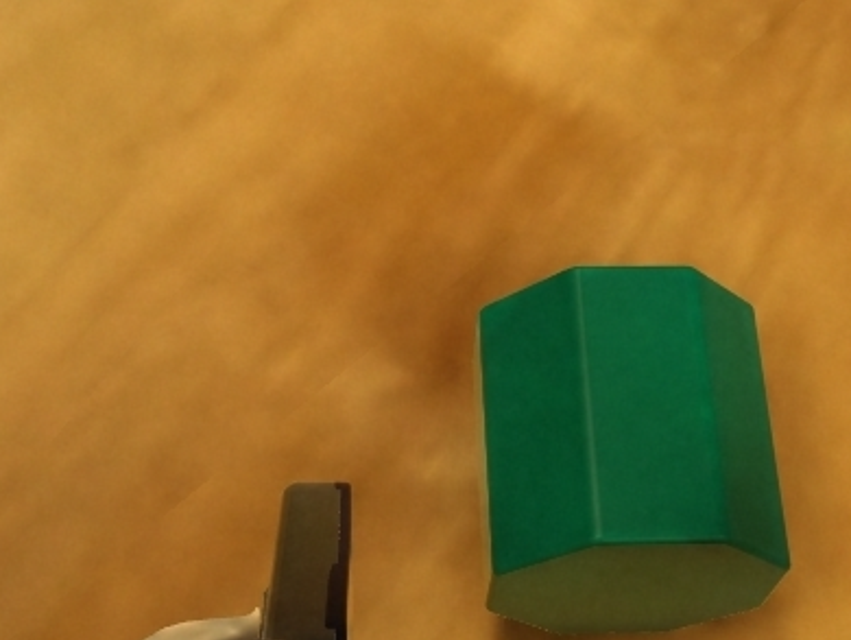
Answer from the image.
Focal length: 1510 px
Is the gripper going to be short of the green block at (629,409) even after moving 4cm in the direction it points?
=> nope
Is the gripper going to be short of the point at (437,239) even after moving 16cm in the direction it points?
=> nope
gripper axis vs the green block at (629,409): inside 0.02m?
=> yep
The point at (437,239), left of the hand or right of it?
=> left
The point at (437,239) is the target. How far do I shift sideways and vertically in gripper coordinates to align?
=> 1.8cm to the left / 1.5cm up
